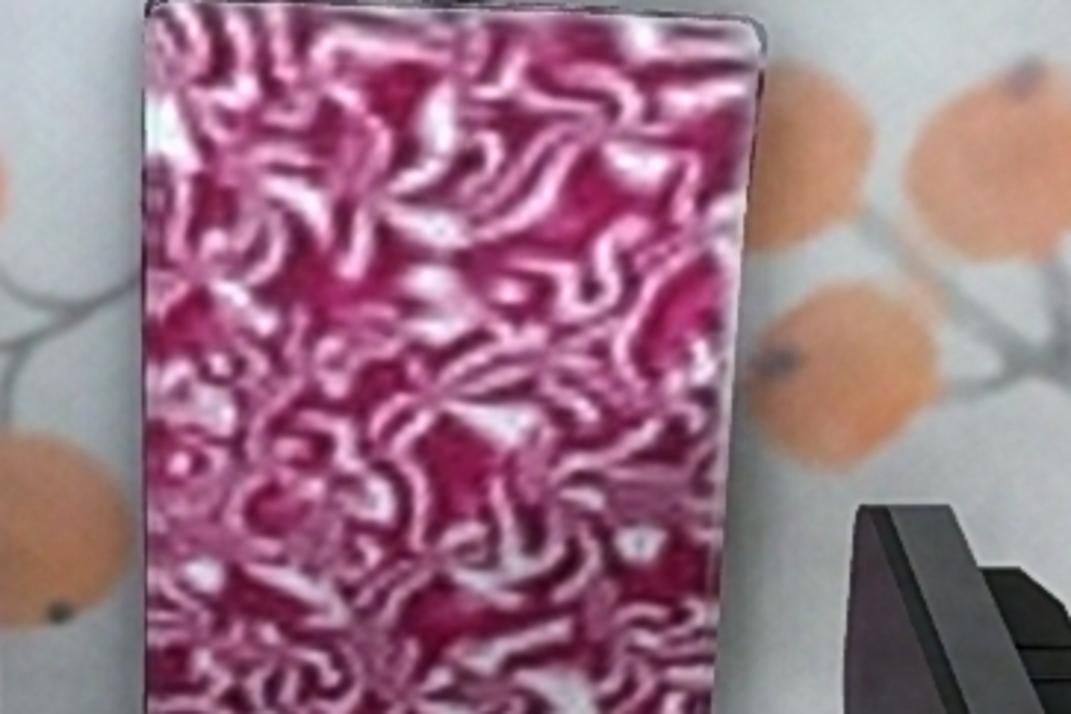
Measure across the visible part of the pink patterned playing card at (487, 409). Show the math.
Physical size: about 5.6 cm
Edges: (148, 398), (731, 417)
Size in pixels = sqrt((731 - 148)^2 + (417 - 398)^2) = 583 px
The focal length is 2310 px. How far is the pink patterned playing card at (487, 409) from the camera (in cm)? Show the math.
Depth = focal length * physical size / size in pixels = 2310 * 5.6 / 583 = 22.2 cm
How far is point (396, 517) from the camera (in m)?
0.23
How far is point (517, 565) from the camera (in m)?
0.23
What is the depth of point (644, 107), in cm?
21.2
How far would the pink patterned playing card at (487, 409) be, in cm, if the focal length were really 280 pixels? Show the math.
Depth = focal length * physical size / size in pixels = 280 * 5.6 / 583 = 2.7 cm
